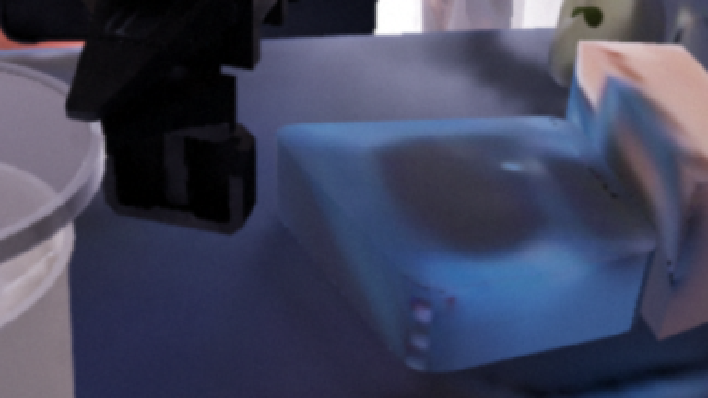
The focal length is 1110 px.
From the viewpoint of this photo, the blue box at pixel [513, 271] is 51.3 centimetres away.
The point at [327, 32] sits 83.8 centimetres from the camera.
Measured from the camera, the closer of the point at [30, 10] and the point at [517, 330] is the point at [30, 10].
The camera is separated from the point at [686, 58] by 59.9 centimetres.
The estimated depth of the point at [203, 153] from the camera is 47.6 centimetres.
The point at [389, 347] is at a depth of 53.9 centimetres.
